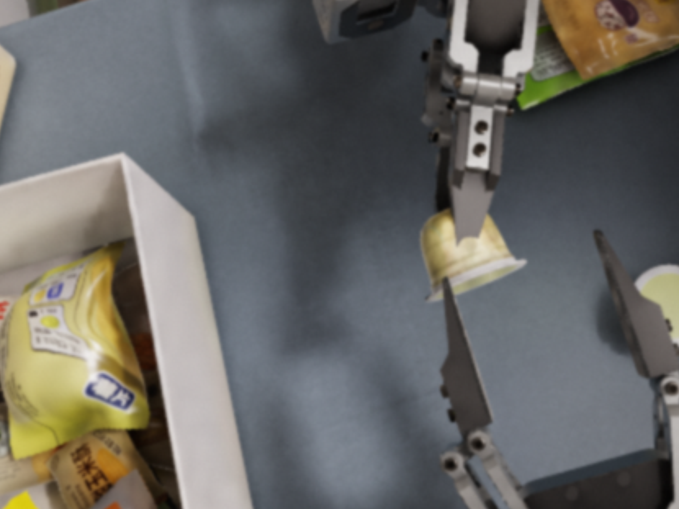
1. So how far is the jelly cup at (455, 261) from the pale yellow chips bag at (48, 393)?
25.7 cm
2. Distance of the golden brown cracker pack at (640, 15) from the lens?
54.6 cm
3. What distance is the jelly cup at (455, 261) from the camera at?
36.8 cm
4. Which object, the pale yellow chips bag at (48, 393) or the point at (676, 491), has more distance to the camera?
the pale yellow chips bag at (48, 393)
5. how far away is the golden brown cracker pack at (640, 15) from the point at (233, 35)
27.5 cm
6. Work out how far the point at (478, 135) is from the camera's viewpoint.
36.8 cm
